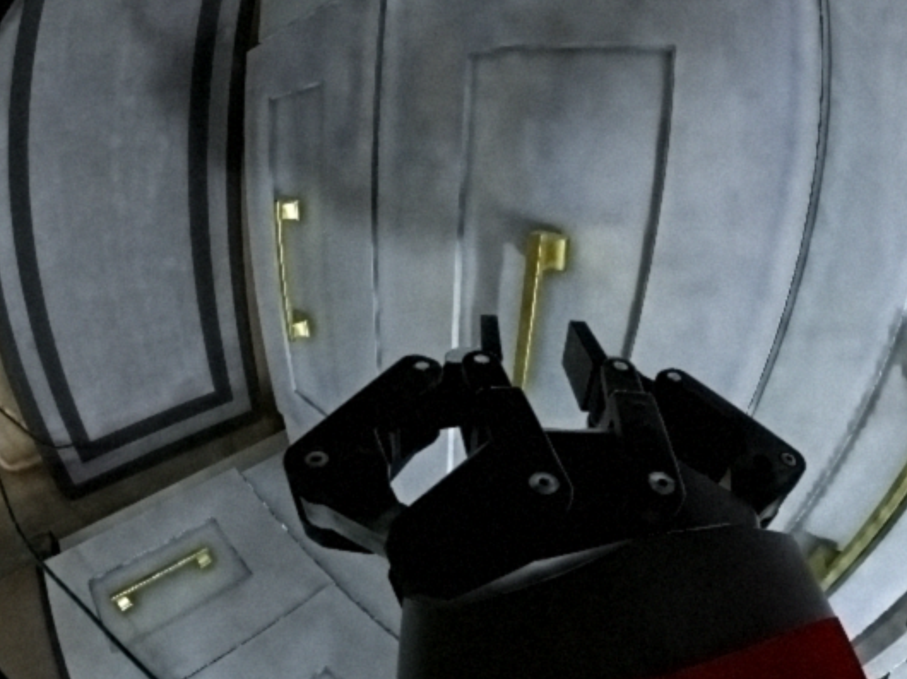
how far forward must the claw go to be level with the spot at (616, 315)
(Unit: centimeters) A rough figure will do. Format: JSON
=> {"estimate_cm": 4}
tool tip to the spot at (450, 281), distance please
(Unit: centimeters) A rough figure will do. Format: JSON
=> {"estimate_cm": 12}
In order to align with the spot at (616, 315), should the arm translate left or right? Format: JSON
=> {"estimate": "right"}
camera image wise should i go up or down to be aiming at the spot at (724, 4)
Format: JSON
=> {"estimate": "up"}
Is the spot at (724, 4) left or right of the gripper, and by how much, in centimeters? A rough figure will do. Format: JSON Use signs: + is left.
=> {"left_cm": -9}
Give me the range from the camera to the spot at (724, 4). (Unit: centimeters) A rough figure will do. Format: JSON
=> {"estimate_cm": 12}
